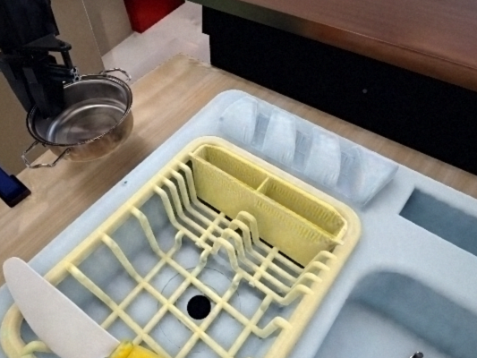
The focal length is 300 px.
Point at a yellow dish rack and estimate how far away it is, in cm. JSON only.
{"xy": [291, 203], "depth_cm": 20.2}
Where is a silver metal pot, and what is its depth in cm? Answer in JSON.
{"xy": [85, 132], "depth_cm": 30.7}
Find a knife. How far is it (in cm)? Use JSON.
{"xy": [23, 281], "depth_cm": 16.3}
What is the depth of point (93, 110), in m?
0.33
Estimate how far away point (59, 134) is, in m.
0.31
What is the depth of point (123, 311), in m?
0.21
